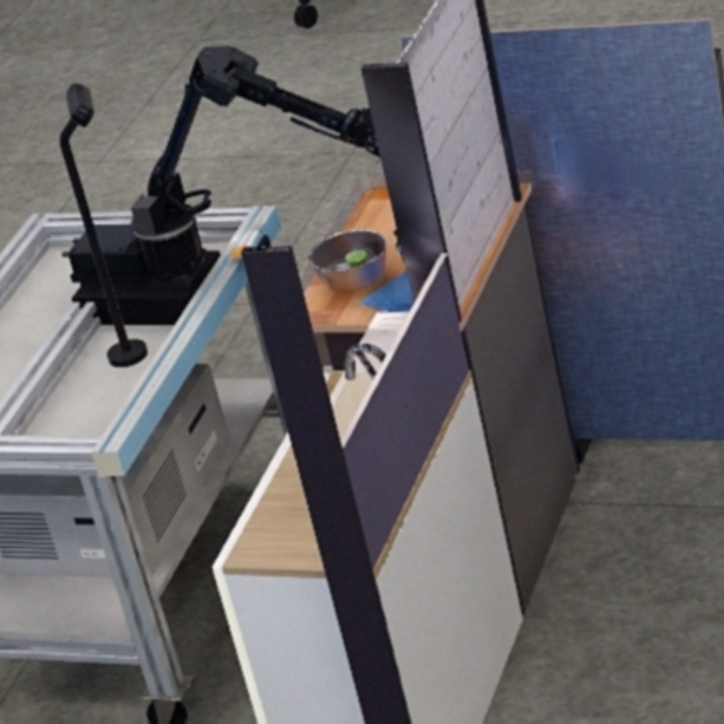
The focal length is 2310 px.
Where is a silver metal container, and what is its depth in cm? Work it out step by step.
Position in the image: (332, 252)
Edges: (310, 261), (385, 261)
Apparent span = 385 - 310 = 75 px
Actual span: about 11.4 cm
Distance from the camera = focal length * actual span / apparent span = 2310 * 11.4 / 75 = 351.1 cm
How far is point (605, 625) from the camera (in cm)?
337.4
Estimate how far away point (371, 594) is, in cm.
286.2
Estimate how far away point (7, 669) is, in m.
3.598
